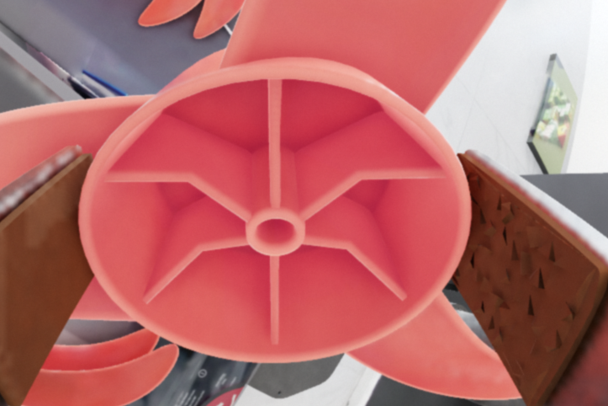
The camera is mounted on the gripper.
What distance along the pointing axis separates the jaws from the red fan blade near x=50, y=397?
about 13.1 centimetres
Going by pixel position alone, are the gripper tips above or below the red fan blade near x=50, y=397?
above
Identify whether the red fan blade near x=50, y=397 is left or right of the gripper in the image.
left
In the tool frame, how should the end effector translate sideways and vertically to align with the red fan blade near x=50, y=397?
left: 18.5 centimetres / down: 24.1 centimetres
